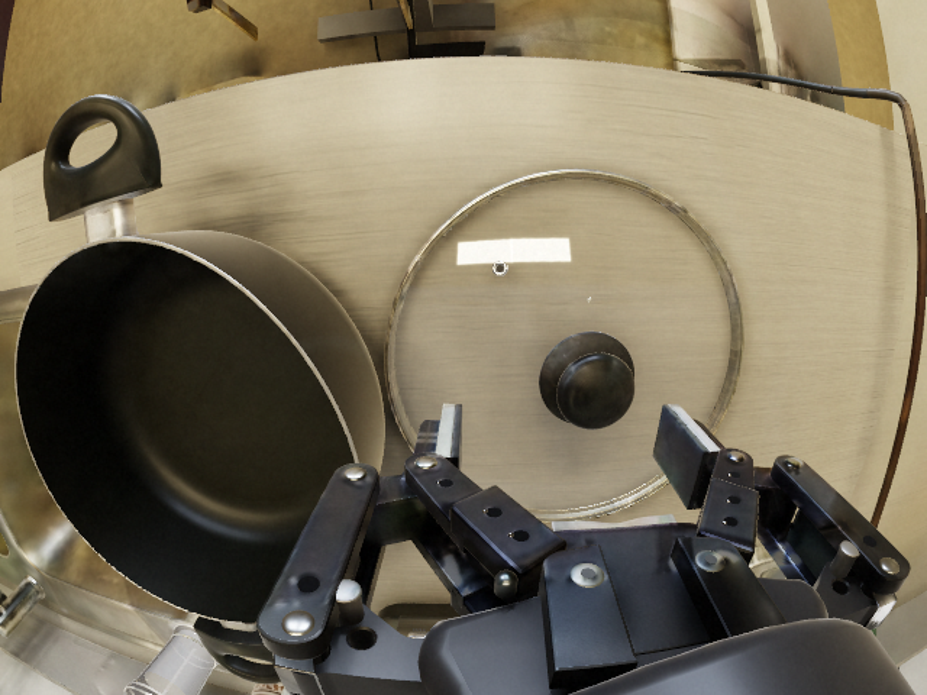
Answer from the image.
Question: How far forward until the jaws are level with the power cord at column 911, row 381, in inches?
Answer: ~3.0 in

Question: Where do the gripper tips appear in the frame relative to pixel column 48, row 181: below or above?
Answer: below

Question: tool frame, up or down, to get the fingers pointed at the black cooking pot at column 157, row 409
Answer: down

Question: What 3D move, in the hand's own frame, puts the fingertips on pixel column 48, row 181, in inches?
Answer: 9.7 in to the left; 4.4 in up; 0.5 in forward

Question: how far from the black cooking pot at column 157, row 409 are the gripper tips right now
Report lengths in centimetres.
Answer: ~31.0 cm

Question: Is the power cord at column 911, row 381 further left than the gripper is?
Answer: no

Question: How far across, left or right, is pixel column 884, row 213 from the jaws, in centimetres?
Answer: 31.5 cm to the right

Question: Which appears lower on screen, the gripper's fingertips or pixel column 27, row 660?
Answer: pixel column 27, row 660

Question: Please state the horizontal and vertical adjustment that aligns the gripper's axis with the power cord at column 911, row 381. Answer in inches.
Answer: 13.1 in to the right; 0.9 in down

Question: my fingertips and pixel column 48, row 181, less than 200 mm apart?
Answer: no

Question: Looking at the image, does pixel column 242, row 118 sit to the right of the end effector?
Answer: no

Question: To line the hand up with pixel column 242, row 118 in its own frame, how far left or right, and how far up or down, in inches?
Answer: 7.2 in to the left; 5.7 in up

